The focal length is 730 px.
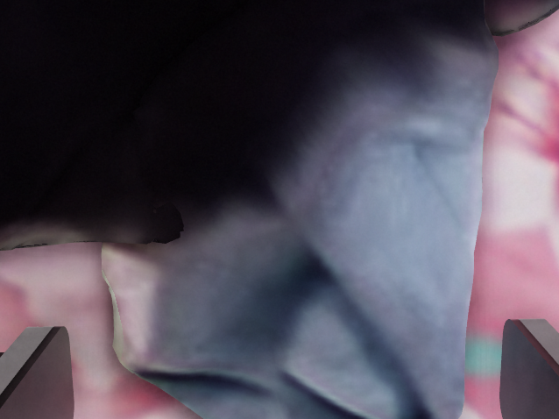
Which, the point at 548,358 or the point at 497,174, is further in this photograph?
the point at 497,174

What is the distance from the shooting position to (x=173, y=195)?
156mm

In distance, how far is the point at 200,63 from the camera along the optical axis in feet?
0.49

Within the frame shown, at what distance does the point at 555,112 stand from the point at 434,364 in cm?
6.0

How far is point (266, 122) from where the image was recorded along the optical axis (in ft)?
0.49

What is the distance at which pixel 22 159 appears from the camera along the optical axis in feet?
0.48

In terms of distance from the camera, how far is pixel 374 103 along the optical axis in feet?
0.47

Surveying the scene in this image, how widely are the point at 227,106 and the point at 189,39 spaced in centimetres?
1.6

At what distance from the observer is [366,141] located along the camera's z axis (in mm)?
146

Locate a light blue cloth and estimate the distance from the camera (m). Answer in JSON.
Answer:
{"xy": [342, 297], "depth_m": 0.152}

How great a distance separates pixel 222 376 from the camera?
16.0 centimetres

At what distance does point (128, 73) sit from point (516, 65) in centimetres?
8.2

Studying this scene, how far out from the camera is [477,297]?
0.17 metres

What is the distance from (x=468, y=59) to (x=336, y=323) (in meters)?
0.06

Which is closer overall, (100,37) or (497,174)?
(100,37)

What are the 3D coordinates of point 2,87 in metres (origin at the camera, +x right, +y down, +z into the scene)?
(-0.051, -0.023, 0.135)

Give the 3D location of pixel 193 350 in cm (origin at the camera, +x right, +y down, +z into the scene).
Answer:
(-1.8, 3.0, 15.5)
